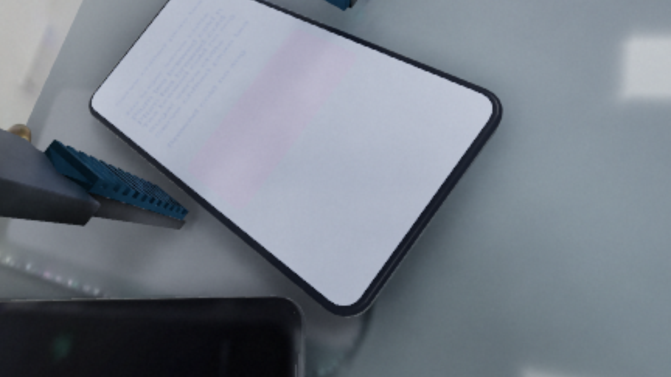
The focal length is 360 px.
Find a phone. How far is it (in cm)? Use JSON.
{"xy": [213, 64], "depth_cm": 14.6}
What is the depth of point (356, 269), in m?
0.104
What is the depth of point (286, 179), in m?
0.120
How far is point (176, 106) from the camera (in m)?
0.146
